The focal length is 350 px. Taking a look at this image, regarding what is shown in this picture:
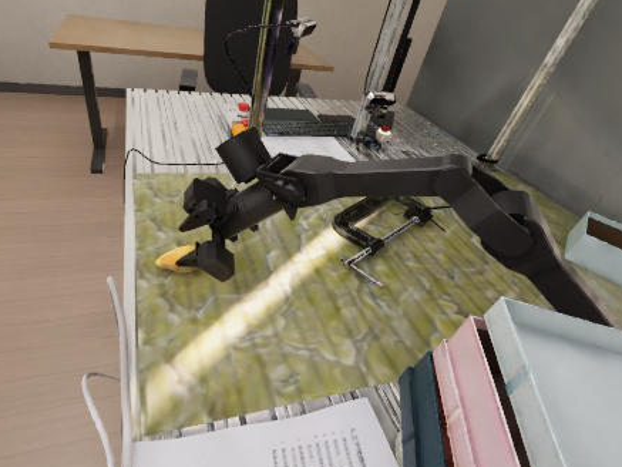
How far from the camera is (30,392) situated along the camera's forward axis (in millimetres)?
1018

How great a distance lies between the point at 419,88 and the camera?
1.65 meters

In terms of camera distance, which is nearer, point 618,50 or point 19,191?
point 618,50

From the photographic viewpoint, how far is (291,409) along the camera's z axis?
46.0 centimetres

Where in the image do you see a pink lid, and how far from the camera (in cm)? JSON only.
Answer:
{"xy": [464, 460], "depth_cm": 30.9}

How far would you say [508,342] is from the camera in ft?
1.04

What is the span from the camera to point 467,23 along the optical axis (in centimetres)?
141.4

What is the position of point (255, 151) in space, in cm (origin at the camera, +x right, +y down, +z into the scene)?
(-8.1, -11.4, 48.7)

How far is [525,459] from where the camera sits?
1.116 feet

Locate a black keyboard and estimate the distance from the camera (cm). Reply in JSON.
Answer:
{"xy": [330, 130], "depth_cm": 124.2}

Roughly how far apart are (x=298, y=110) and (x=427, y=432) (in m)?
1.23

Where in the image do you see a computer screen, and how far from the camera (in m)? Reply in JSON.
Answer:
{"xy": [416, 3], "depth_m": 1.042}

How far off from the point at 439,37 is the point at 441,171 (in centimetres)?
139.2

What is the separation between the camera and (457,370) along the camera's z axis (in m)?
0.36

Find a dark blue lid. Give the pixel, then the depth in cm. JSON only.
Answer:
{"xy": [409, 440], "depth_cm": 38.4}

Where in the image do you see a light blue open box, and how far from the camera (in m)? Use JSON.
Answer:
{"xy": [615, 256], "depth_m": 0.867}

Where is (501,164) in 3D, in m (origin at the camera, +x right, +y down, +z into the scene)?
(0.651, -0.239, 1.334)

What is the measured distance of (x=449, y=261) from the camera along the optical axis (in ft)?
2.65

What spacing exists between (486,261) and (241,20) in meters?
1.62

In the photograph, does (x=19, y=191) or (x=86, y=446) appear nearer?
(x=86, y=446)

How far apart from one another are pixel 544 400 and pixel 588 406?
0.127 ft

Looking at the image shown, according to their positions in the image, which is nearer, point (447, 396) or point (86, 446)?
point (447, 396)
